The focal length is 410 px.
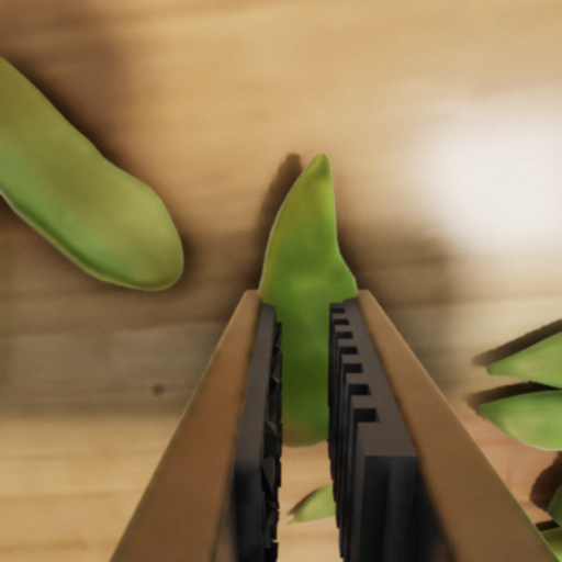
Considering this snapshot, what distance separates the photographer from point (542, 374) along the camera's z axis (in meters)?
0.069

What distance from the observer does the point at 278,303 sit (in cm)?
6.2

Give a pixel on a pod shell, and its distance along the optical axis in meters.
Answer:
(290, 259), 0.061 meters

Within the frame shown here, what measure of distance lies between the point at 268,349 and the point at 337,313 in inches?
0.58

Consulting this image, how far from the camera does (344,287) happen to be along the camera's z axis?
63mm

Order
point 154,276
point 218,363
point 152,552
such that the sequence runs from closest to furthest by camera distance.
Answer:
point 152,552 < point 218,363 < point 154,276

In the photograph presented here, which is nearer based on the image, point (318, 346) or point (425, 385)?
point (425, 385)

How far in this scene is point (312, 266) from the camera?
0.061 meters

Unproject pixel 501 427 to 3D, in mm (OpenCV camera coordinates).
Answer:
(40, 27, 73)

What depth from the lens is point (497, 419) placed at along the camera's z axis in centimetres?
7.3

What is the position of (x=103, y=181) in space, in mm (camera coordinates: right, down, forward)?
(-27, -15, 62)

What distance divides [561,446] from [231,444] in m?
0.068

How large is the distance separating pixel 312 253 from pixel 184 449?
0.035 meters

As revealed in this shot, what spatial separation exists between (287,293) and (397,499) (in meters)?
0.035

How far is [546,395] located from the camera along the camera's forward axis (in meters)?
0.073

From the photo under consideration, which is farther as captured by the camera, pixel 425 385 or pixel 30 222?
pixel 30 222

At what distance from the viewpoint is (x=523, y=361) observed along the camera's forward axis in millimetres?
70

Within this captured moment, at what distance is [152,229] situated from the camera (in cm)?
6.4
